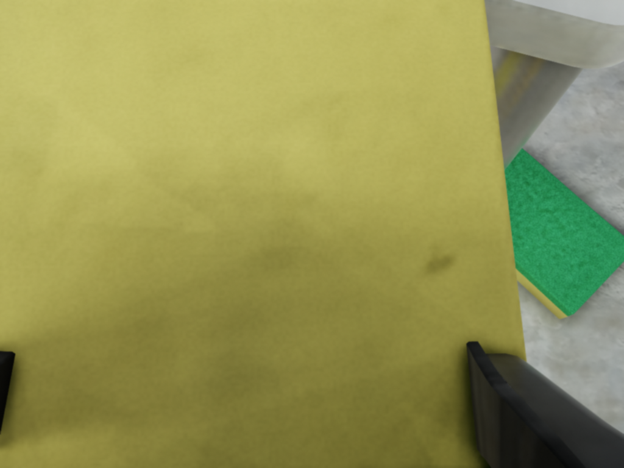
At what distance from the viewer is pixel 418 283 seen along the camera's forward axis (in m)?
0.085

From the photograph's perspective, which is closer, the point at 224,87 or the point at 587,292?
the point at 224,87

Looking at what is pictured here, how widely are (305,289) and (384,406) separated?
0.053 feet

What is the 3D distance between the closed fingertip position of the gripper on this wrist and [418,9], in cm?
5.5

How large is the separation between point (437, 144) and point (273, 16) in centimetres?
2.9

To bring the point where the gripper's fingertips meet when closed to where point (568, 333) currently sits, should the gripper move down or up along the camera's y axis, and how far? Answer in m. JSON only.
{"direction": "down", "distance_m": 0.048}

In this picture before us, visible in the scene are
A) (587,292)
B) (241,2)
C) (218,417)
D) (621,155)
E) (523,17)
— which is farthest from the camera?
(621,155)

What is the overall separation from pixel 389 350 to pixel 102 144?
0.147 feet

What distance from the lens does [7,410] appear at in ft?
0.263

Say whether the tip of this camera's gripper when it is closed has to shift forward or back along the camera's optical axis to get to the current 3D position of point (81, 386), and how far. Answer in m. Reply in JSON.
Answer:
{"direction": "back", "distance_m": 0.017}

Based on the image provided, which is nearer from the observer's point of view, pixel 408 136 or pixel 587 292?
pixel 408 136

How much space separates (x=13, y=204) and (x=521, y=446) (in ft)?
0.214

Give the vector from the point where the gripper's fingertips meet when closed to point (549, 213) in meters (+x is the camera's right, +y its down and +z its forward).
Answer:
(0.169, -0.032, 0.386)

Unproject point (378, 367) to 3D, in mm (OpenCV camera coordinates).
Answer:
(8, 15, 82)

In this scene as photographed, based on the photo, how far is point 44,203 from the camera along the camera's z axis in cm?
8.9

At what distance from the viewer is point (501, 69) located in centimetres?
18.2

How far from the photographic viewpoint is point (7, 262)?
8.7 cm

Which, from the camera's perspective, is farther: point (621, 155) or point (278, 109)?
point (621, 155)

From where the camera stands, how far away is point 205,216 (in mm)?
88

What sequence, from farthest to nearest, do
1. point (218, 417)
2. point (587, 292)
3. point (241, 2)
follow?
point (587, 292) > point (241, 2) > point (218, 417)

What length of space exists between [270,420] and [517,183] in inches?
17.27

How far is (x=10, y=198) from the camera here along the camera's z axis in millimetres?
90

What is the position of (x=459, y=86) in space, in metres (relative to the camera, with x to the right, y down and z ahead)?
(0.020, -0.020, 0.096)

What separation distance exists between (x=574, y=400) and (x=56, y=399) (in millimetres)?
55

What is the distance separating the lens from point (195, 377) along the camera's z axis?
0.081 m

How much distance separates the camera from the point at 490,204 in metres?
0.090

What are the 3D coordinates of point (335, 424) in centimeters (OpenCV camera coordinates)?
(0.3, 2.1, 7.9)
